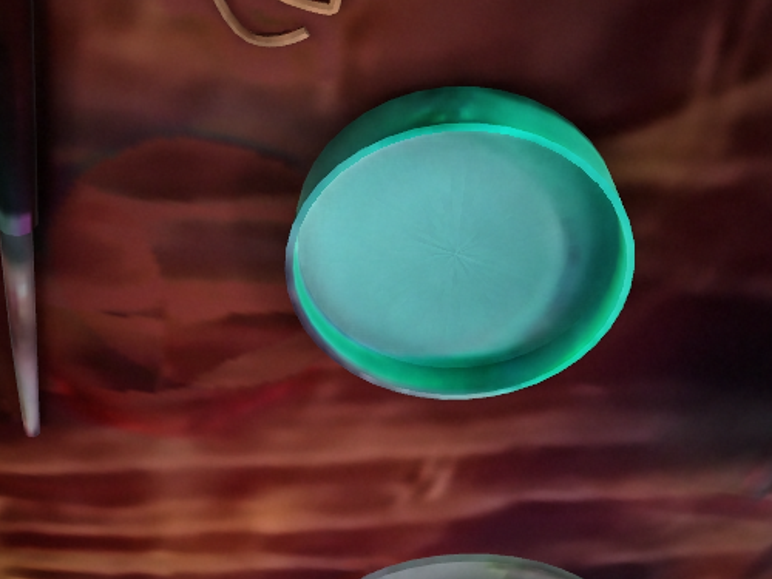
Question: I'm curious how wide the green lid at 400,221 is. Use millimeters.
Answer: 66 mm

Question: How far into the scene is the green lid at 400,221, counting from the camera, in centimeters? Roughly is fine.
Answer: 17 cm

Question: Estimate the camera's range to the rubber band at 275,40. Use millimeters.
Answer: 158 mm

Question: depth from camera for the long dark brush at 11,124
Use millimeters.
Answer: 163 mm

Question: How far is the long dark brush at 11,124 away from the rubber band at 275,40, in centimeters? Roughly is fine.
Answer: 5 cm

